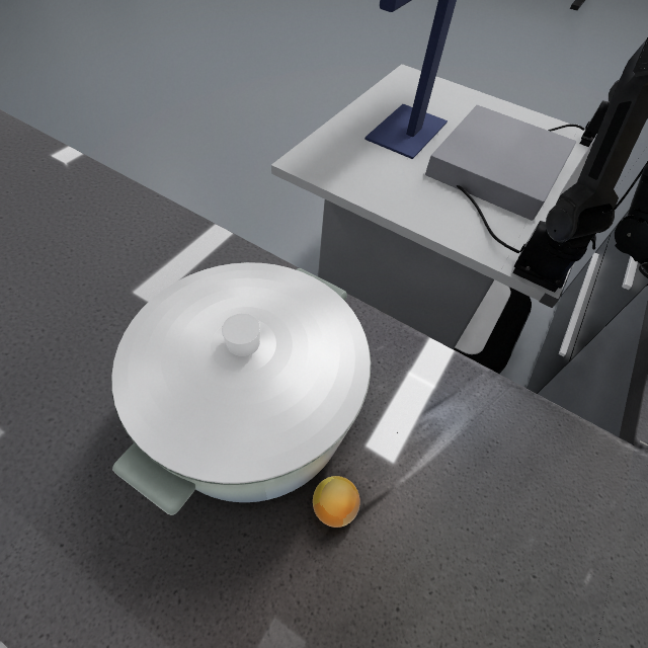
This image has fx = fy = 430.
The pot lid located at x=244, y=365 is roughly 251mm across.
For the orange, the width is 50mm.
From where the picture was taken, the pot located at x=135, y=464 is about 393mm away.
